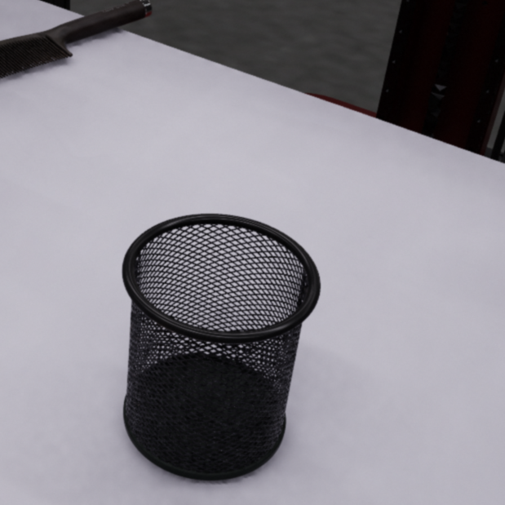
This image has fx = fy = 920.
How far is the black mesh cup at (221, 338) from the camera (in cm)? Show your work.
True size ≈ 12.9 cm
Opposite edges: (221, 213), (221, 480)
Size in pixels = 480 - 213 = 267 px
Depth = focal length * true size / size in pixels = 920 * 12.9 / 267 = 44.4 cm
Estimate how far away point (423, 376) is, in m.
0.517
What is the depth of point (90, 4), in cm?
249.5
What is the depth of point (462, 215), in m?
0.645
